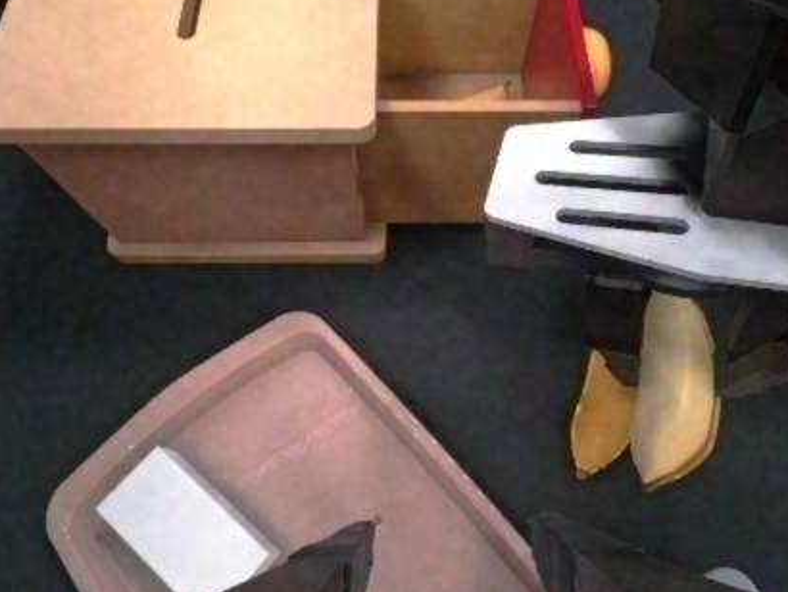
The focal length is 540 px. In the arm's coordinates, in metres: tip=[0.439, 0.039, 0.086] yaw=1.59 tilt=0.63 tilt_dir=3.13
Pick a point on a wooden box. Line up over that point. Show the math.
Wooden box: pixel (185, 14)
Spot straight below the gripper: (436, 529)
Error right in the image ≈ -0.104 m
Error up in the image ≈ 0.195 m
Image right, in the arm's axes = (cos(yaw), sin(yaw)) = (cos(1.59), sin(1.59)) = (-0.019, 1.000)
Image up, in the arm's axes = (-sin(yaw), cos(yaw)) = (-1.000, -0.019)
Move = error right × image right + error up × image up = -0.104 × (-0.019, 1.000) + 0.195 × (-1.000, -0.019) = (-0.193, -0.108) m
Target = tip + move = (0.439, 0.039) + (-0.193, -0.108) = (0.246, -0.069) m
Length of the move = √((-0.193)² + (-0.108)²) = 0.221 m
Lined up before the move (within 0.02 m)? 0.221 ≥ 0.02, so no
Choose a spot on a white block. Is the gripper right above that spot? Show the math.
White block: pixel (168, 542)
Spot straight below the gripper: (436, 529)
Error right in the image ≈ -0.111 m
Error up in the image ≈ -0.005 m
Image right, in the arm's axes = (cos(yaw), sin(yaw)) = (cos(1.59), sin(1.59)) = (-0.019, 1.000)
Image up, in the arm's axes = (-sin(yaw), cos(yaw)) = (-1.000, -0.019)
Move = error right × image right + error up × image up = -0.111 × (-0.019, 1.000) + (-0.005) × (-1.000, -0.019) = (0.007, -0.111) m
Target = tip + move = (0.439, 0.039) + (0.007, -0.111) = (0.446, -0.072) m
Length of the move = √(0.007² + (-0.111)²) = 0.111 m
Lined up (within 0.02 m)? 0.111 ≥ 0.02, so no
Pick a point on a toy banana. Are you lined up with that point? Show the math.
Toy banana: pixel (669, 366)
Spot straight below the gripper: (436, 529)
Error right in the image ≈ 0.094 m
Error up in the image ≈ 0.061 m
Image right, in the arm's axes = (cos(yaw), sin(yaw)) = (cos(1.59), sin(1.59)) = (-0.019, 1.000)
Image up, in the arm's axes = (-sin(yaw), cos(yaw)) = (-1.000, -0.019)
Move = error right × image right + error up × image up = 0.094 × (-0.019, 1.000) + 0.061 × (-1.000, -0.019) = (-0.063, 0.093) m
Target = tip + move = (0.439, 0.039) + (-0.063, 0.093) = (0.376, 0.132) m
Length of the move = √((-0.063)² + 0.093²) = 0.112 m
Lined up (within 0.02 m)? 0.112 ≥ 0.02, so no
